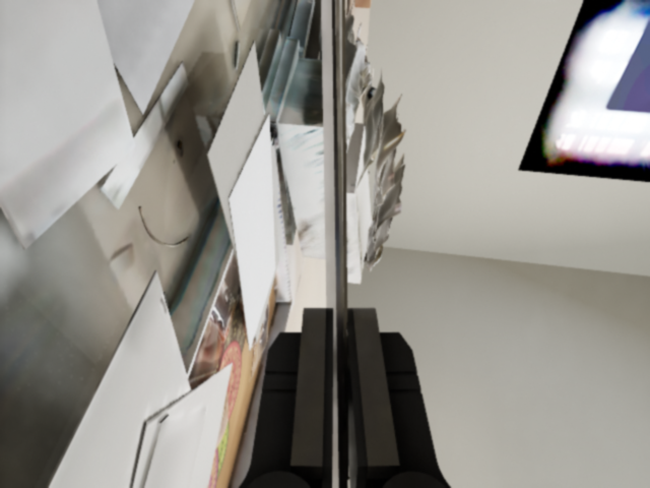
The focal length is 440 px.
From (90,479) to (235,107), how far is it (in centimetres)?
24.5

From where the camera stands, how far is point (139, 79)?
0.26 m

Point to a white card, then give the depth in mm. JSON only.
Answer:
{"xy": [255, 175], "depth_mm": 405}

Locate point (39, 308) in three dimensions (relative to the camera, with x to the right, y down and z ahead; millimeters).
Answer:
(-132, 30, 206)

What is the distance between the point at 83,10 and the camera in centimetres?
20.7

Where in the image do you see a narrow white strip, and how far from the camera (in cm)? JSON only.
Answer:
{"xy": [143, 144], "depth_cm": 27.5}

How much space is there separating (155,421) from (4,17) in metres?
0.20

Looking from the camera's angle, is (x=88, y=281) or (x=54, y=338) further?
(x=88, y=281)

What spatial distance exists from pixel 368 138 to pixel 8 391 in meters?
0.47

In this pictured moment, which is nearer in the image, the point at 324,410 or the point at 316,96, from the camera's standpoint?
the point at 324,410

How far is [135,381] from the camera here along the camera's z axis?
0.695 ft

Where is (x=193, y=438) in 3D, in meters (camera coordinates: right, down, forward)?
(-0.103, 0.152, 0.347)

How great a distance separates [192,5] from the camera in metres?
0.32

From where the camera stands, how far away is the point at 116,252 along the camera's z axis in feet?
0.86

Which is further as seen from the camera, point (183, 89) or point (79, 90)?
point (183, 89)

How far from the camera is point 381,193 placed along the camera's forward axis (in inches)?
22.32

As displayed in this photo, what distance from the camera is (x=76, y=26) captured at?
0.668ft

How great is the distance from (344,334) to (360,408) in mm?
18

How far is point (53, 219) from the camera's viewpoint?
204 millimetres
